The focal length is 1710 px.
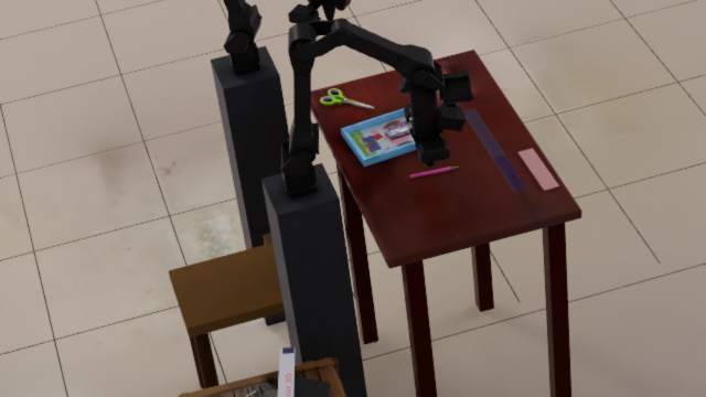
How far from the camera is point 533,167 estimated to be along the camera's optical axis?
3.70m

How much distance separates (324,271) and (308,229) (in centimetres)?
13.0

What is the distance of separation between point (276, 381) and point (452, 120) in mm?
701

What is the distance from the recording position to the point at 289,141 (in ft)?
12.03

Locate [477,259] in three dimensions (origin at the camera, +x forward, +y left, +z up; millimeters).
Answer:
(4389, -318, -157)

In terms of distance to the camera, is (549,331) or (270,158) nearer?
(549,331)

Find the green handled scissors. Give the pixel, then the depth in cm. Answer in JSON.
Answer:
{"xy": [340, 98], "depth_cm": 397.6}

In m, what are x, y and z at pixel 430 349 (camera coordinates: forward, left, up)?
(3.751, -0.170, -0.330)

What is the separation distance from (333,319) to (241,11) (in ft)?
2.48

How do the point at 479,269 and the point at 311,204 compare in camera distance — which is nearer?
the point at 311,204

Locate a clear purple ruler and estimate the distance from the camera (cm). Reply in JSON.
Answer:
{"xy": [473, 115], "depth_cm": 387.5}

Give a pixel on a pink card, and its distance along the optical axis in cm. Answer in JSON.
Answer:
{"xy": [541, 173], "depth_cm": 368.0}

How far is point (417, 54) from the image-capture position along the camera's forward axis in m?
3.53

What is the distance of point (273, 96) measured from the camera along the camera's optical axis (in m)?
4.13

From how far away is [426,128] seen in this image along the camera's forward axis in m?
3.62

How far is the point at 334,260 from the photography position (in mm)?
3792

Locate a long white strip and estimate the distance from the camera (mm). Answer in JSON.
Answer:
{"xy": [287, 367], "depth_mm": 3761}

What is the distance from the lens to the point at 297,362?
4042mm

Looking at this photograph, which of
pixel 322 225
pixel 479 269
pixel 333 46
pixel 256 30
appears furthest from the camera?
pixel 479 269

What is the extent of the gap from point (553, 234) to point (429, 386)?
45.7 cm

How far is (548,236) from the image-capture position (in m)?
3.66
